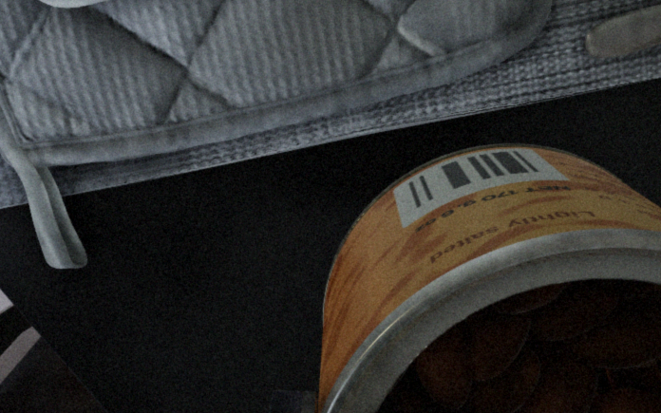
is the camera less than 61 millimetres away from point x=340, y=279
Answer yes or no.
no
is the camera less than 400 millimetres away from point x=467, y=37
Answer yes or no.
yes
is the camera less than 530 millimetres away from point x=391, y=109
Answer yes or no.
yes
